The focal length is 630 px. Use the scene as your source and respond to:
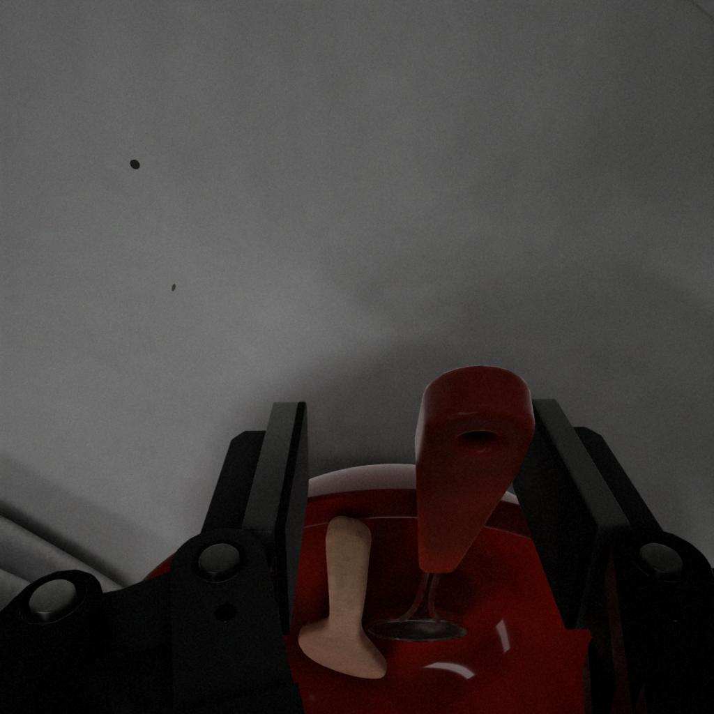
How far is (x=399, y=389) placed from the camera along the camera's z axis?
18.5 centimetres

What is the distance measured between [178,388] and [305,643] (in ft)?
0.303

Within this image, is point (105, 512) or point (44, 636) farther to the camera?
point (105, 512)

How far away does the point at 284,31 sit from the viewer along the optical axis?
0.470 ft

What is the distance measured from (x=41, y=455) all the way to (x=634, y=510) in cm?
17.7

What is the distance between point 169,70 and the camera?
148mm

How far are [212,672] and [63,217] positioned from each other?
5.36 inches

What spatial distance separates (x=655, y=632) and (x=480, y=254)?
0.368ft

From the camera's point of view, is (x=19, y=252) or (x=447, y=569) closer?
(x=447, y=569)

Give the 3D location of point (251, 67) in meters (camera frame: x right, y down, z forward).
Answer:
(-0.025, -0.067, 0.147)

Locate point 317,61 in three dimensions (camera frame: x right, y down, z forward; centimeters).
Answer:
(-0.9, -6.8, 14.6)

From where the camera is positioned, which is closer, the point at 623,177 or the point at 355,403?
the point at 623,177

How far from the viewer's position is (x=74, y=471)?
203 millimetres

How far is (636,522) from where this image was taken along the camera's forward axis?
0.301ft

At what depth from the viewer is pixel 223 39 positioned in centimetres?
14.4

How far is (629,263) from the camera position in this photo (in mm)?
165

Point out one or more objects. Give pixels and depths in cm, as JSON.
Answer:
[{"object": "wooden spoon", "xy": [349, 539], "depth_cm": 13.3}]

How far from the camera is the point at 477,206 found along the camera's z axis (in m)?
0.160
